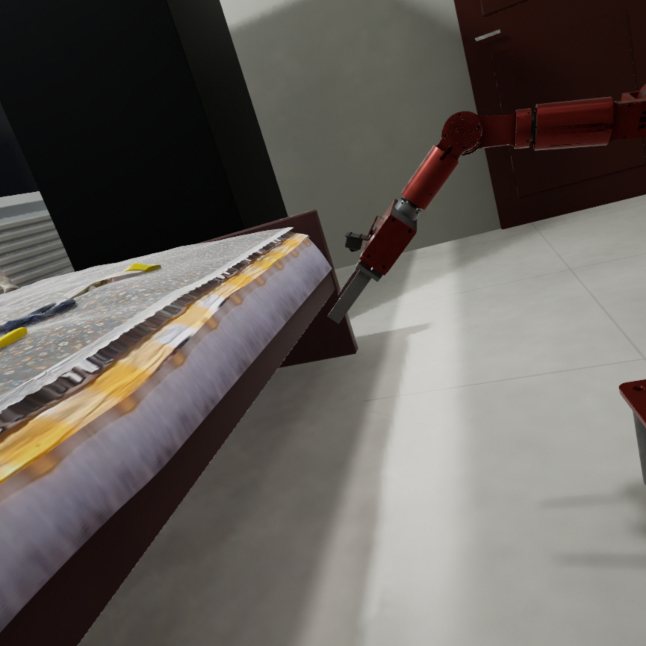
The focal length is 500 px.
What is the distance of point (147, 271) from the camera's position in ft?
3.949

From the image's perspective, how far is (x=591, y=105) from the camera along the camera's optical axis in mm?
636

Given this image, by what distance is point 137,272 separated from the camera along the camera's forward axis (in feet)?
3.845

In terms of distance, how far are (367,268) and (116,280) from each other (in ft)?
2.255

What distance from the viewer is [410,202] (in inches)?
27.98

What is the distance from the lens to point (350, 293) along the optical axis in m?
0.730

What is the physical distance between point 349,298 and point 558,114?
0.365 meters

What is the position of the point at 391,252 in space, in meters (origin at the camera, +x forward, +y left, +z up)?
(0.672, -0.093, 0.096)

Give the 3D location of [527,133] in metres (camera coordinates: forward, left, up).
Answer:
(0.665, -0.273, 0.253)

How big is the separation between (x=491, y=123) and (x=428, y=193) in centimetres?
12.9

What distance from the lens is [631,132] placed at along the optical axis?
0.645 metres

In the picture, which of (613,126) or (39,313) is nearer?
(613,126)

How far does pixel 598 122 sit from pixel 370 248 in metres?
0.326

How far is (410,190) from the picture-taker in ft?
2.301

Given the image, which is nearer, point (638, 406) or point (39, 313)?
point (638, 406)

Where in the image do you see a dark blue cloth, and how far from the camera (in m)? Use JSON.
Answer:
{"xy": [45, 312], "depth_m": 0.996}

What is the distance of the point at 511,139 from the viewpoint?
688 mm

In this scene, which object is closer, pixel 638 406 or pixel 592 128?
pixel 638 406
